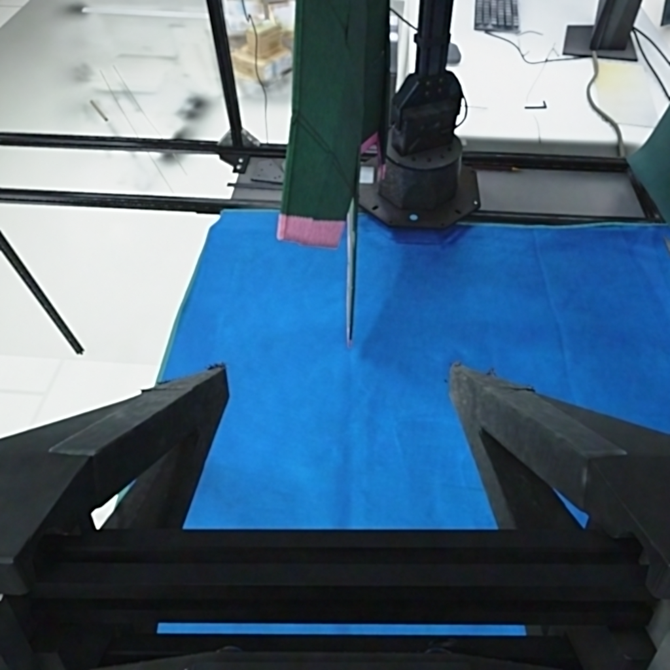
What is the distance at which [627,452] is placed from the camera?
0.09 m

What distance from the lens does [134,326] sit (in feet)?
5.38

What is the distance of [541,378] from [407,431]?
196 millimetres

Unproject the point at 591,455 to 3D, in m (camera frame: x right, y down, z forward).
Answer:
(0.043, 0.020, 0.084)

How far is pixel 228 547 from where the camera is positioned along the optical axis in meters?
0.08

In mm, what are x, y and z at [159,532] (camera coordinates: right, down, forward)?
(-29, 33, 83)

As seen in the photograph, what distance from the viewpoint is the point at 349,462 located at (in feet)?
1.94

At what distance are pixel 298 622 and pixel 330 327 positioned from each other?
2.081ft

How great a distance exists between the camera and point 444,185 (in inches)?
30.11

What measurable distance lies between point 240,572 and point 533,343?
26.76 inches

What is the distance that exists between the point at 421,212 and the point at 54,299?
1.43m

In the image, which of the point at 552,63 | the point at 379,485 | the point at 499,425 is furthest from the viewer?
the point at 552,63

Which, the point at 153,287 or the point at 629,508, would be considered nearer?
the point at 629,508

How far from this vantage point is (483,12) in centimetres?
134.4

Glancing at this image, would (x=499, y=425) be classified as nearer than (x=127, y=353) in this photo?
Yes

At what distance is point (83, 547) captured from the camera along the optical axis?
81 mm

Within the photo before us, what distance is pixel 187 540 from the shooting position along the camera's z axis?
0.08m

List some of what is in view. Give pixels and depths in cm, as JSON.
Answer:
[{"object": "black computer equipment", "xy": [586, 40], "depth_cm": 124.8}, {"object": "cable", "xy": [621, 148], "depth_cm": 97.7}, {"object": "plate", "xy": [275, 176], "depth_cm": 91.0}, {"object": "short-sleeved garment", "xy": [329, 163], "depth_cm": 30.6}]
